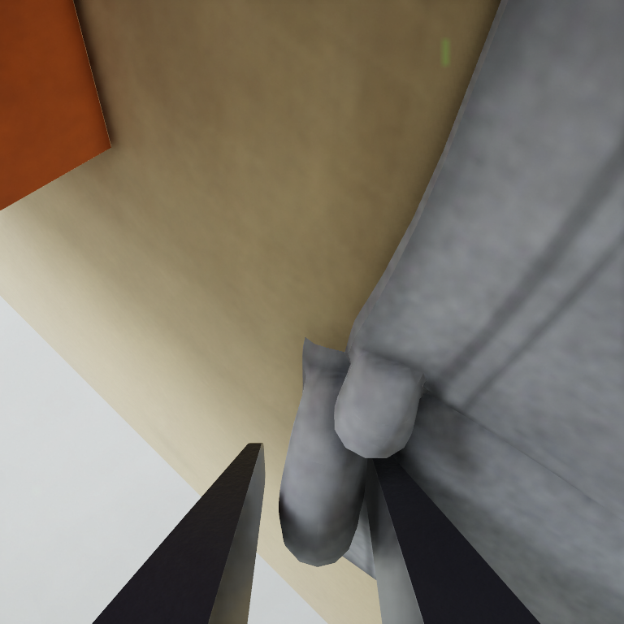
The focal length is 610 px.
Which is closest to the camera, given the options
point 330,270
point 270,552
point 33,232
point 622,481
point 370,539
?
point 622,481

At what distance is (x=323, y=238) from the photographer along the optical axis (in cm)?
10.1

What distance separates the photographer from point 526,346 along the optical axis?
71 millimetres

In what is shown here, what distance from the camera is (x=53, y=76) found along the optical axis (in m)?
0.11

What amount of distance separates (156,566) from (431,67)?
0.224 feet

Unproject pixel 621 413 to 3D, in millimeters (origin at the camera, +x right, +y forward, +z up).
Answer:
(34, 68, -11)

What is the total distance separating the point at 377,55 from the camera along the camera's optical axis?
0.07 m

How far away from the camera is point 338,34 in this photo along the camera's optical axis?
7.3 centimetres

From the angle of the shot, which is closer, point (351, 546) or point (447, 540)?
point (447, 540)

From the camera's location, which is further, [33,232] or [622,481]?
[33,232]

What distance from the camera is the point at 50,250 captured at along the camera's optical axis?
23.5 cm

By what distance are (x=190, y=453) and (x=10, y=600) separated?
24.0 cm

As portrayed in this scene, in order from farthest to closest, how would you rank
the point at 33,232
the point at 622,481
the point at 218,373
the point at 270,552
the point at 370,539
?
the point at 270,552 → the point at 33,232 → the point at 218,373 → the point at 370,539 → the point at 622,481

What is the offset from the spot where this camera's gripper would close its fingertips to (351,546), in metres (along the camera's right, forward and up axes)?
(0.009, 0.029, -0.027)

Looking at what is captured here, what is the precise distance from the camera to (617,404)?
67mm

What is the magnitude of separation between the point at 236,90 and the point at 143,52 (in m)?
0.02

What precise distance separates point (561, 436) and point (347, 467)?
0.03m

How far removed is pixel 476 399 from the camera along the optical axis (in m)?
0.08

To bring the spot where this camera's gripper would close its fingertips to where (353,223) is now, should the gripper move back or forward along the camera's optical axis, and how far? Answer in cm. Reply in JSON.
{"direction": "back", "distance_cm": 2.0}

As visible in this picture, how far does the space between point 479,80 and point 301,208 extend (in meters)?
0.05

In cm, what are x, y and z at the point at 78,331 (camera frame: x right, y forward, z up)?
(-11.4, 29.6, -0.9)

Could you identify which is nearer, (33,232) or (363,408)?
(363,408)

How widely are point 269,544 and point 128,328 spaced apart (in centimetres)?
13.5

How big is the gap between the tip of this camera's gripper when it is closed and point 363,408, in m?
0.03

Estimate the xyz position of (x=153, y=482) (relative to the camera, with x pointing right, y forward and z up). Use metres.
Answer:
(-0.124, 0.475, -0.133)

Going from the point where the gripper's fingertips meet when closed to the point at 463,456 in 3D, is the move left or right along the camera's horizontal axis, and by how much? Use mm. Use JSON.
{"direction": "right", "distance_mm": 23}

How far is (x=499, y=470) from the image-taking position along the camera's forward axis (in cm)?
9.1
